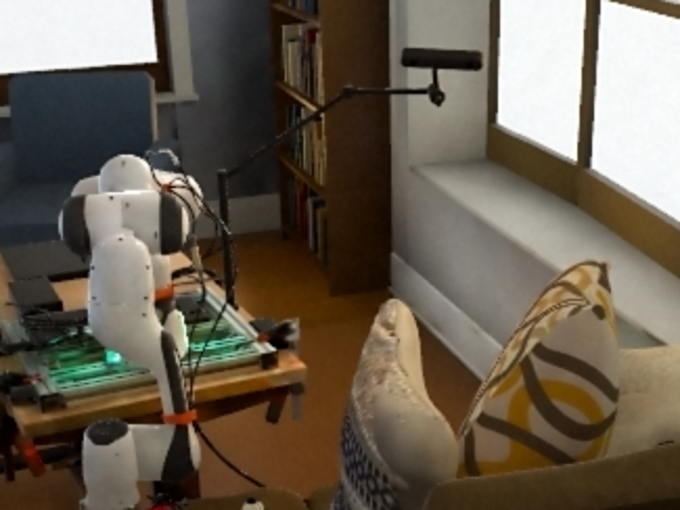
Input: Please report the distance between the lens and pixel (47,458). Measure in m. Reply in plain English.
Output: Roughly 3.42 metres.
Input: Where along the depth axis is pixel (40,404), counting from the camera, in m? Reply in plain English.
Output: The depth is 2.27 metres.
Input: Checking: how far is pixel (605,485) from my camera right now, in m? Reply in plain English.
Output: Around 1.66 metres.
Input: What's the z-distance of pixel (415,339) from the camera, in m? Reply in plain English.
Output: About 2.23 metres from the camera.
